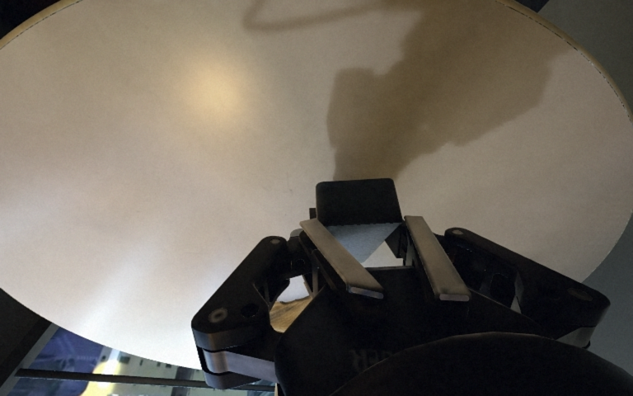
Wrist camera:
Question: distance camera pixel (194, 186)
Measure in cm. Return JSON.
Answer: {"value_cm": 21.8}

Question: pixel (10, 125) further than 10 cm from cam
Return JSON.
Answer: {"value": true}

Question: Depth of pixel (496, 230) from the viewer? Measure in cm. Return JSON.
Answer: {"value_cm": 27.7}

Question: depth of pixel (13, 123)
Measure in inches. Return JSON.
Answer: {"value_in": 6.8}

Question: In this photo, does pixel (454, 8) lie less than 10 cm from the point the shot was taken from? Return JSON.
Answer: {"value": false}

